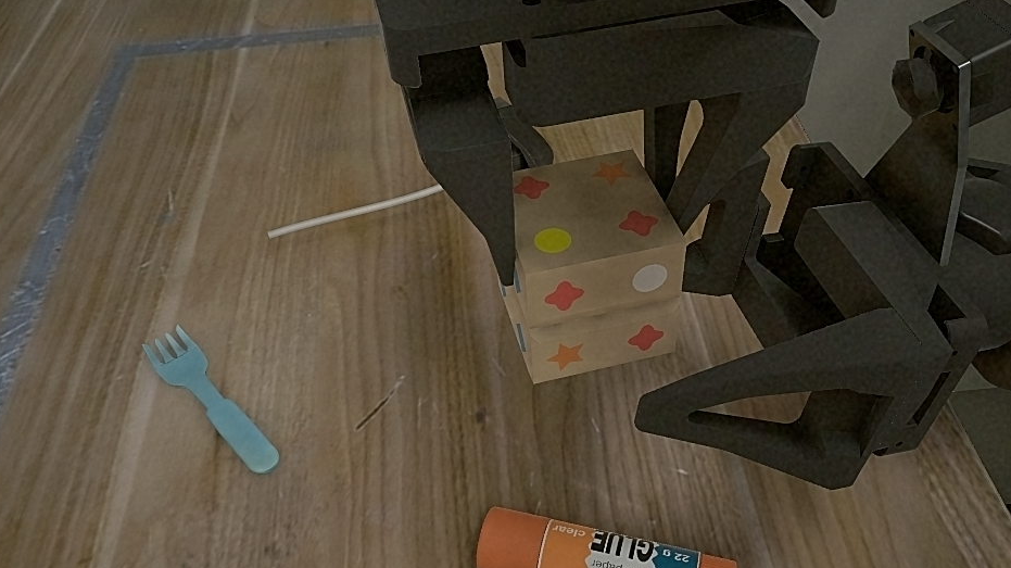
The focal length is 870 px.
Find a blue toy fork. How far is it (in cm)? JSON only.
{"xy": [241, 433], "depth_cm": 41.5}
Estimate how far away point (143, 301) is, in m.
0.49
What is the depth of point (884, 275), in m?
0.27
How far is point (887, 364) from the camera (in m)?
0.25
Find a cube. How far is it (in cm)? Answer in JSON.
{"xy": [584, 263], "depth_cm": 24.2}
